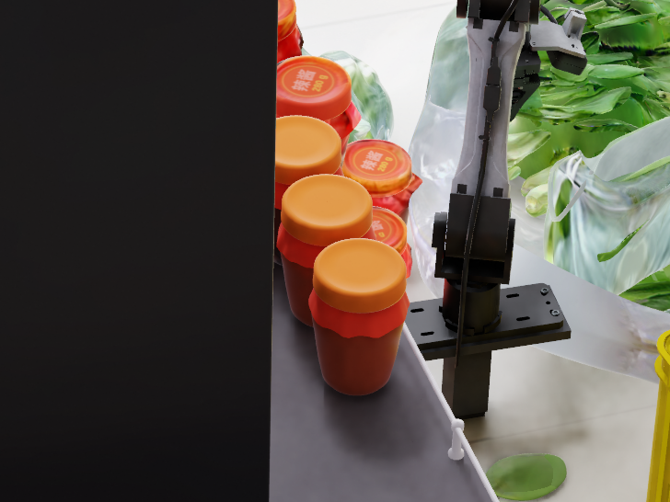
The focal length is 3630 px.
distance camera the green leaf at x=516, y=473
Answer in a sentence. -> From the viewpoint of this photo, the green leaf at x=516, y=473 is 4.00 metres away.
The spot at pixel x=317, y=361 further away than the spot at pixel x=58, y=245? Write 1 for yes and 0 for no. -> 1
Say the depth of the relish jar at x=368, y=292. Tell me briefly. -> The relish jar at x=368, y=292 sits 3.31 metres from the camera.
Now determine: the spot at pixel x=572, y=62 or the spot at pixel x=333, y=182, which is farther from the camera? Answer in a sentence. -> Checking the spot at pixel x=572, y=62 against the spot at pixel x=333, y=182, the farther from the camera turns out to be the spot at pixel x=572, y=62.
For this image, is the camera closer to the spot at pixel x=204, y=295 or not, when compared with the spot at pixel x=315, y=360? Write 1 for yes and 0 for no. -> 1
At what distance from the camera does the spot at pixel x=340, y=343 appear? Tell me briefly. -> The spot at pixel x=340, y=343 sits 3.35 metres from the camera.
